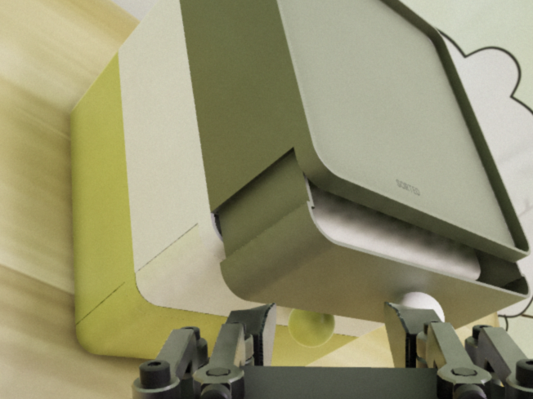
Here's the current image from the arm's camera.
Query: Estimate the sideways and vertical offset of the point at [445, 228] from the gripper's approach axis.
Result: 6.2 centimetres right / 2.1 centimetres up
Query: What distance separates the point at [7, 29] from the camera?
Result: approximately 45.4 centimetres
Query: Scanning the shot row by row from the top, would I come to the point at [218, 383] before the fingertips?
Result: no
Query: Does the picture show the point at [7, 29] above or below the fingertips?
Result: above
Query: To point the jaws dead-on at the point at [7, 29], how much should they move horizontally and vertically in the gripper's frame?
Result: 23.5 centimetres left / 14.6 centimetres up
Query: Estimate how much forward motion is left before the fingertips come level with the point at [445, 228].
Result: approximately 8.7 centimetres
